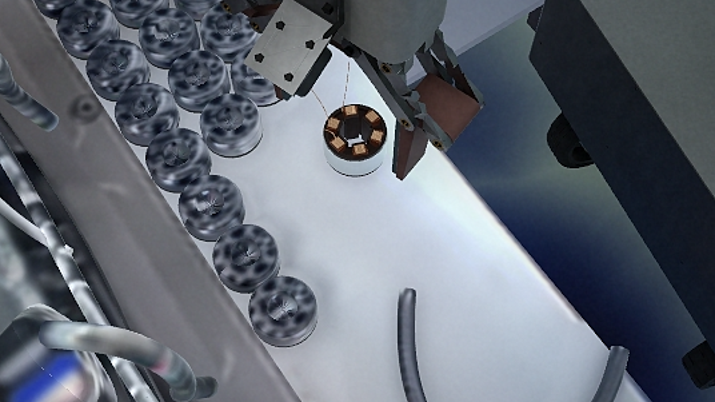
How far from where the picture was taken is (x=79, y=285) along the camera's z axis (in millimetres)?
470

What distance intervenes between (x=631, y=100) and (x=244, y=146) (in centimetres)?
68.0

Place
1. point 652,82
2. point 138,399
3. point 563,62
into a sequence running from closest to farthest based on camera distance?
point 138,399
point 652,82
point 563,62

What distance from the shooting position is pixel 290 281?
49.1 cm

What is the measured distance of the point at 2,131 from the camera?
0.521 m

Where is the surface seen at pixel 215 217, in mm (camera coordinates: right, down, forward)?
(-77, 9, 507)

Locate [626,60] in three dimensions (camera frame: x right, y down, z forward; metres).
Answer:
(0.302, -0.157, 1.085)

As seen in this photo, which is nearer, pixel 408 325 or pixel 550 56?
pixel 408 325

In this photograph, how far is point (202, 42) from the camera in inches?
22.40

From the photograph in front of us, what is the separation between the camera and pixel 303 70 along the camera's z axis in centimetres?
39.3

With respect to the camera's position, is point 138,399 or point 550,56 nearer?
point 138,399

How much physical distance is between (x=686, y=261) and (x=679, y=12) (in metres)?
0.286

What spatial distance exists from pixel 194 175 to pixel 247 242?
0.050m

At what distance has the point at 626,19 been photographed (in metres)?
1.110

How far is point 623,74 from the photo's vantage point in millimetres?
1089

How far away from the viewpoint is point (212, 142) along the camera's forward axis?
1.739 feet

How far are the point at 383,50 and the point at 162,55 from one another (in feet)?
0.681
